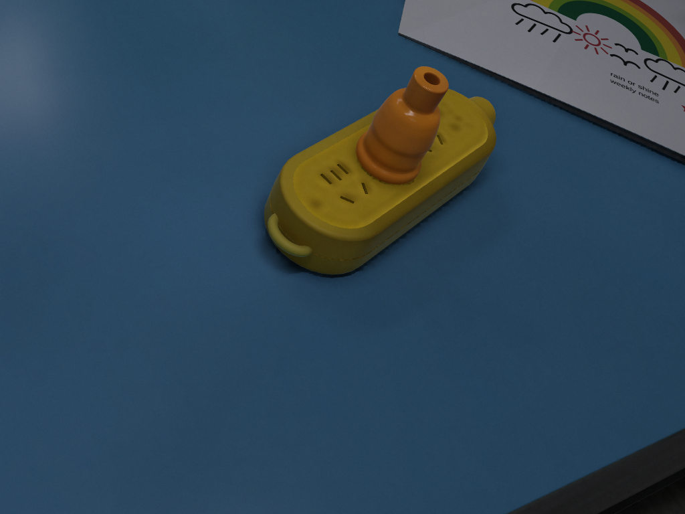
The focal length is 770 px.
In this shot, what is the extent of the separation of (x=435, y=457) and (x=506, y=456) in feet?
0.117

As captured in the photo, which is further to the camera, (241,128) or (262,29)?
(262,29)

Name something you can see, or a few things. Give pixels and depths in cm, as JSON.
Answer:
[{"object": "yellow power strip", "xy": [333, 221], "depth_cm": 35.3}]

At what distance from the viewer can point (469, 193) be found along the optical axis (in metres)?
0.445

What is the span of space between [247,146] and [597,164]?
24.0 centimetres

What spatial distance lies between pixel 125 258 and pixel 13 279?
47 mm

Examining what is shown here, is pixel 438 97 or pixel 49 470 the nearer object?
pixel 49 470

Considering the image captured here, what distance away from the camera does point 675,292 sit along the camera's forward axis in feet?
1.491

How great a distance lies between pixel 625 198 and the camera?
493mm

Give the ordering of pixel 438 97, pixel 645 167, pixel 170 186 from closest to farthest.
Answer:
1. pixel 438 97
2. pixel 170 186
3. pixel 645 167

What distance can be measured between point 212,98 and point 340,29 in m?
0.121

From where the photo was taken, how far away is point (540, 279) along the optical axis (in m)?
0.422

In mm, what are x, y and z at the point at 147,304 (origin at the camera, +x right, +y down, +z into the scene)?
(-83, 20, 329)

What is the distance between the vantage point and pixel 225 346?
330mm

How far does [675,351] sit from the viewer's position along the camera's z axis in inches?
16.70

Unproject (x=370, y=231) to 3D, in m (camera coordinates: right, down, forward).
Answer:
(0.013, -0.012, 0.357)

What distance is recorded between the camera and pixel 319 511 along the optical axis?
300mm

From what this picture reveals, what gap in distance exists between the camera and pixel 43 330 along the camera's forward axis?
306 mm
